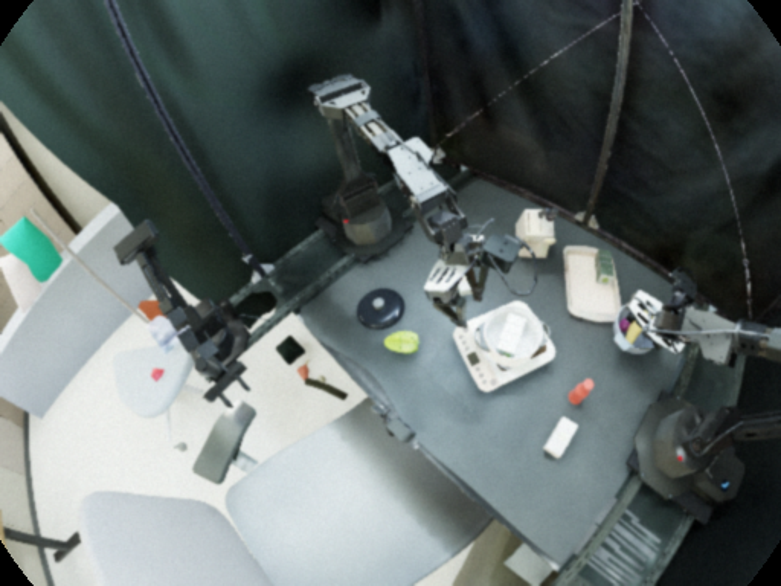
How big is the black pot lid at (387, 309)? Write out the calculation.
Actual size ~ 11.2 cm
Edges: (356, 309), (404, 309)
Size in pixels = 404 - 356 = 48 px
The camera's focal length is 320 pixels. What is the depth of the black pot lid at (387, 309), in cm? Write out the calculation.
Depth = focal length * actual size / size in pixels = 320 * 11.2 / 48 = 74.7 cm
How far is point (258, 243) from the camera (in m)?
0.825
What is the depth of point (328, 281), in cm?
83.1
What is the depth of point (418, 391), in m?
0.618
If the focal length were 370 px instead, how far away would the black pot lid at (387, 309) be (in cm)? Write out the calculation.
Depth = focal length * actual size / size in pixels = 370 * 11.2 / 48 = 86.3 cm
